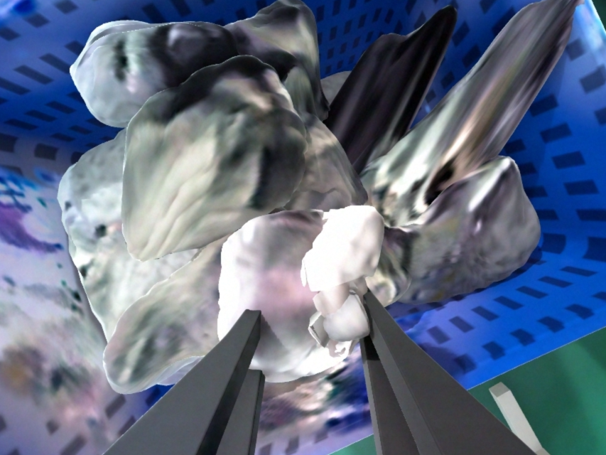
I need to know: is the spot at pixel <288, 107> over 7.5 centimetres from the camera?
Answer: yes
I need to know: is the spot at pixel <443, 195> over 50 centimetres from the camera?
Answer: no
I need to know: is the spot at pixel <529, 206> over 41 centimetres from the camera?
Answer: no
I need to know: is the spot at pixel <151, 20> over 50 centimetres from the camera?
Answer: no
